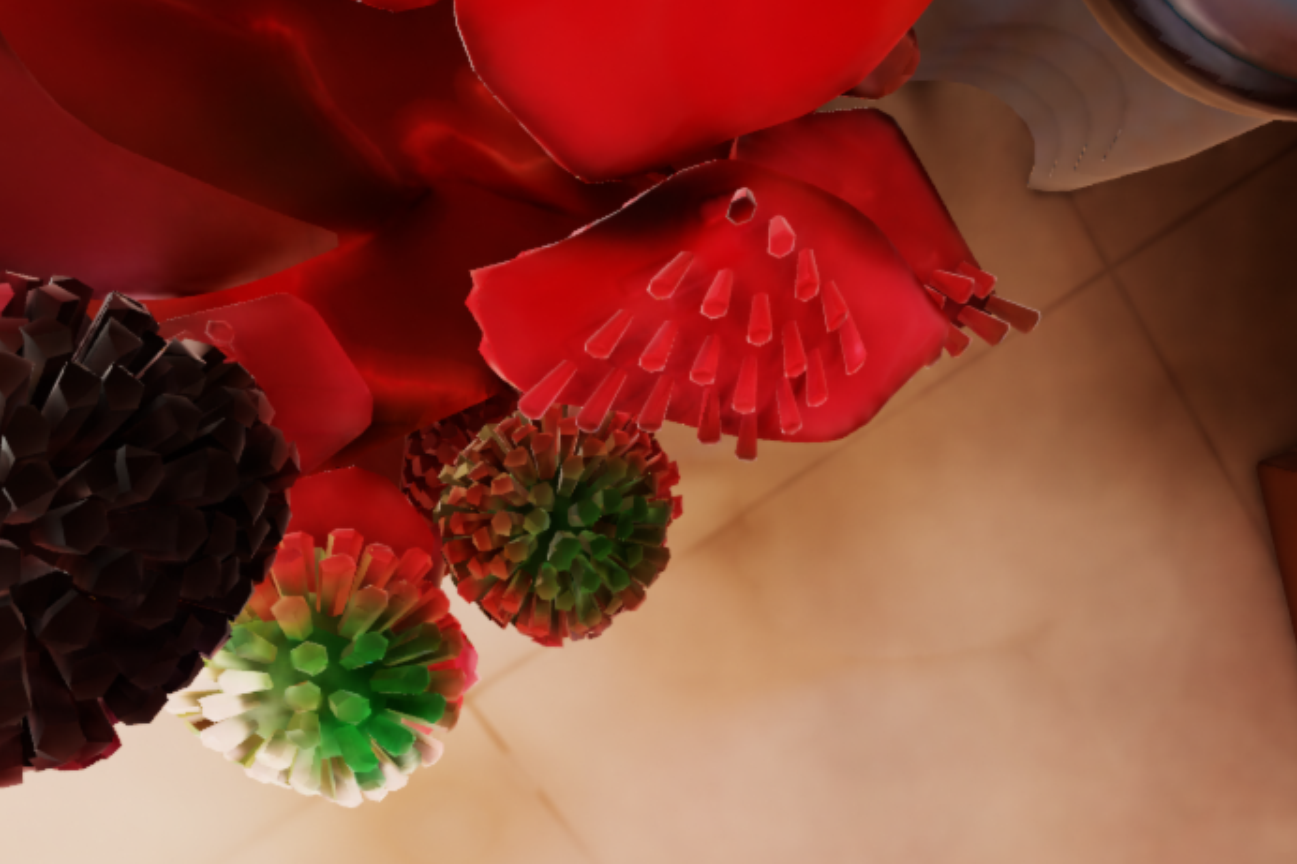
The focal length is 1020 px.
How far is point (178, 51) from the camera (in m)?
0.36
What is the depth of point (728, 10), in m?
0.27
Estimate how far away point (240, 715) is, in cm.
30.8
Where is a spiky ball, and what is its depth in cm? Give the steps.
Position in the image: (521, 490)
Opposite edges: (435, 509), (667, 540)
Size in the image = √((667 - 435)² + (540 - 509)²) = 234 px
Physical size ≈ 8.9 cm
Depth = focal length × physical size / size in the image = 1020 × 8.9 / 234 = 38.8 cm
